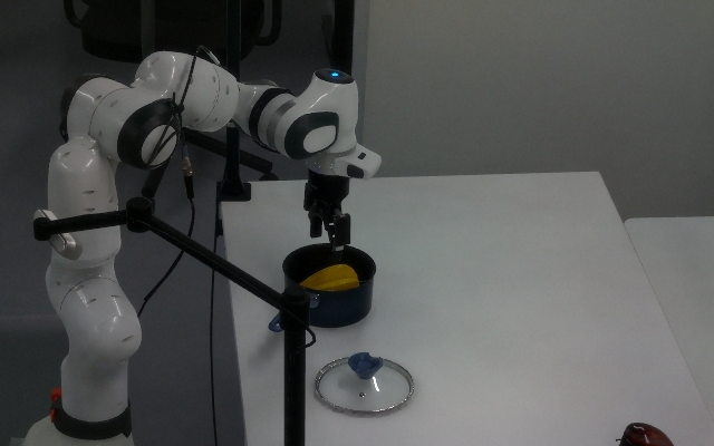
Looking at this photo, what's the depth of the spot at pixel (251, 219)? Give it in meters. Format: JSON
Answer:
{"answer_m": 3.95}
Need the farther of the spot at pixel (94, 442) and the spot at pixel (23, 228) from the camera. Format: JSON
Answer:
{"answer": "spot at pixel (23, 228)"}
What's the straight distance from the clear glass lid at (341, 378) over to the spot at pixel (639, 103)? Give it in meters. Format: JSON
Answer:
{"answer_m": 1.50}
